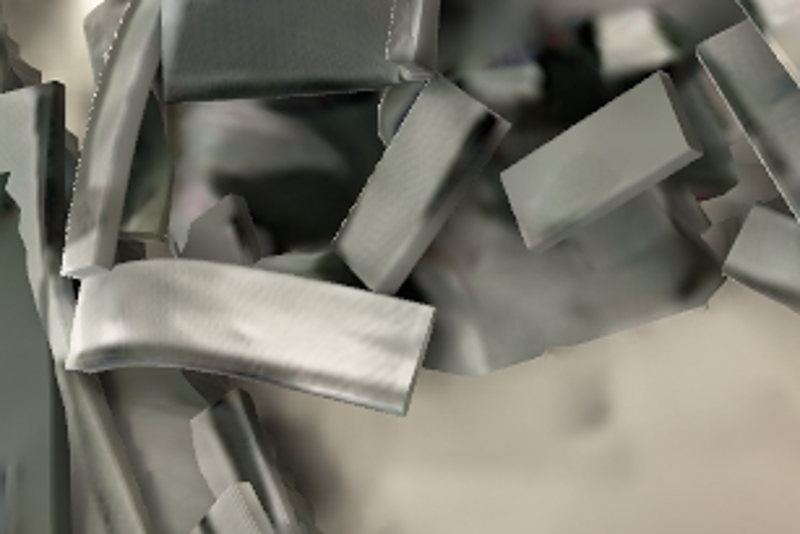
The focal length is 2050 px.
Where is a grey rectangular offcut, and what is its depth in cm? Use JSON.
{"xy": [392, 196], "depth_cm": 51.7}
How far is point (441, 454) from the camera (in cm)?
52.1
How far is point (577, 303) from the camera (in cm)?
50.0
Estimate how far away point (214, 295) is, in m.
0.526
